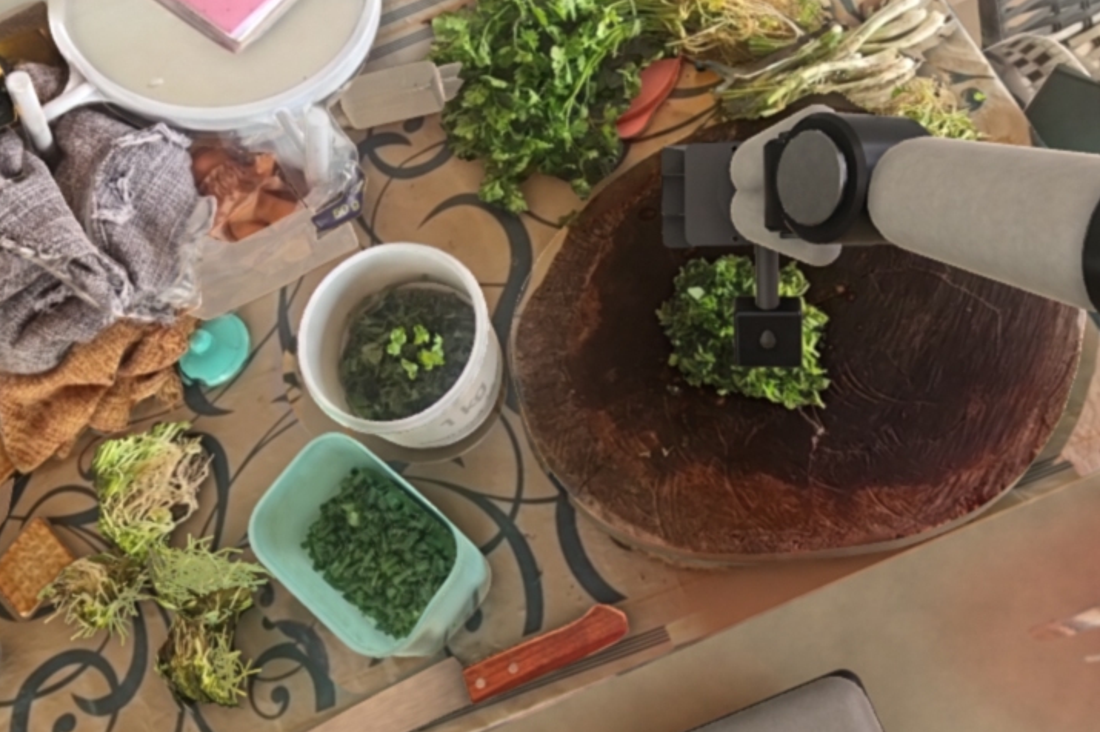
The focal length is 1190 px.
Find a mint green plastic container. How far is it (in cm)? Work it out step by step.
Pixel: (291, 509)
Opposite edges: (281, 473), (453, 634)
Size in pixels = √((453 - 281)² + (634 - 473)²) = 236 px
True size ≈ 17.6 cm
Depth = focal length × true size / size in pixels = 1190 × 17.6 / 236 = 88.7 cm
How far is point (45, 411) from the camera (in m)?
1.039
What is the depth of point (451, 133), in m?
1.079
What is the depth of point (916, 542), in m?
0.860
